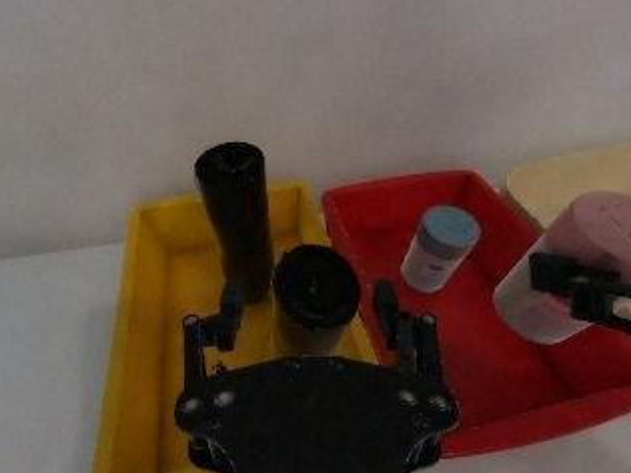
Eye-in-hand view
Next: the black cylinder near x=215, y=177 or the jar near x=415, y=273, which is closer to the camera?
the black cylinder
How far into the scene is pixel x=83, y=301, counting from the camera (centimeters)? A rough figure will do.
31 cm
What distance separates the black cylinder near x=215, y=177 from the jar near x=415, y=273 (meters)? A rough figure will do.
0.22 m
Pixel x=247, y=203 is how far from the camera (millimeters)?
206 mm
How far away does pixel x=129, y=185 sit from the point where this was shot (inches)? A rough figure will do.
12 in
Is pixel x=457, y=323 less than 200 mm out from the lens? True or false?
false
